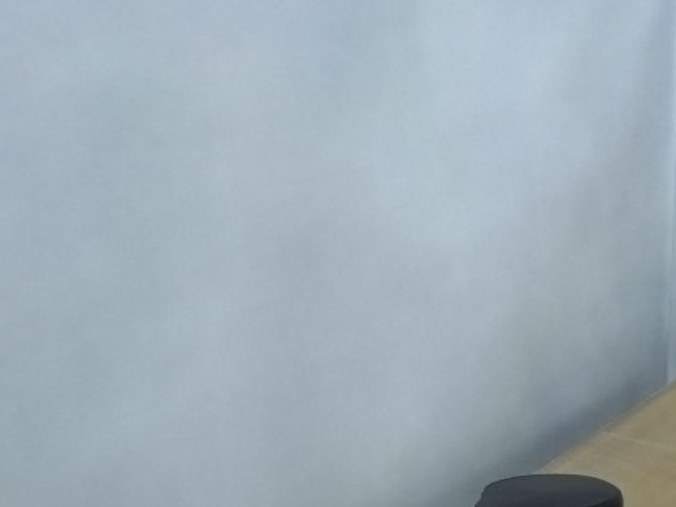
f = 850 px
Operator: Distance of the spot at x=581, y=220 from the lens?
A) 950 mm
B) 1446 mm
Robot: A) 950 mm
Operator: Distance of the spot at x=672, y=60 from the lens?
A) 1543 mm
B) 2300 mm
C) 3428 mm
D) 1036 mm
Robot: D) 1036 mm
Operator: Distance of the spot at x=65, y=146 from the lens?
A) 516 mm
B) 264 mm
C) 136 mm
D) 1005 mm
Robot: A) 516 mm
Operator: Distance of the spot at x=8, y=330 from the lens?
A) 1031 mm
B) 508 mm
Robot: B) 508 mm
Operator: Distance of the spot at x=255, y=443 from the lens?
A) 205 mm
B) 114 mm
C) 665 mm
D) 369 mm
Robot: C) 665 mm
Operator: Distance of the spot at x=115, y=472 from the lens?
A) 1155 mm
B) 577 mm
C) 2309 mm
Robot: B) 577 mm
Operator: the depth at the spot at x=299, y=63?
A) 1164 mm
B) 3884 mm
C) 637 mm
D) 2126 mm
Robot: C) 637 mm
